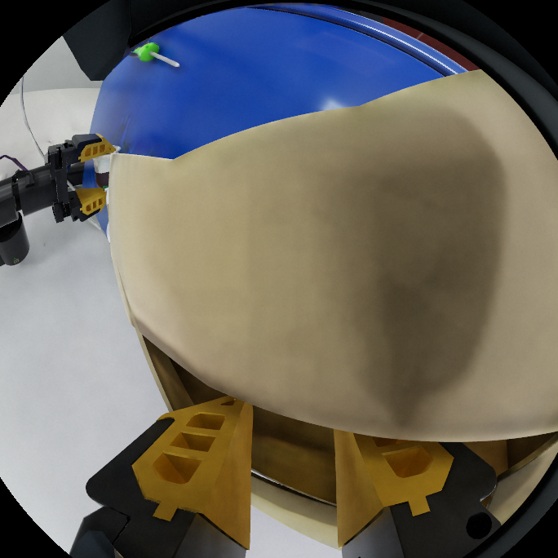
Does the screwdriver at [165, 59] appear closer to the camera than point [121, 155] in this picture?
Answer:
No
Please determine how far apart the screwdriver at [165, 59] and point [121, 155] are.
Answer:
About 21.1 centimetres.
What is the Euclidean distance between point [299, 37] and point [106, 433]?
Answer:
Just about 41.1 centimetres.
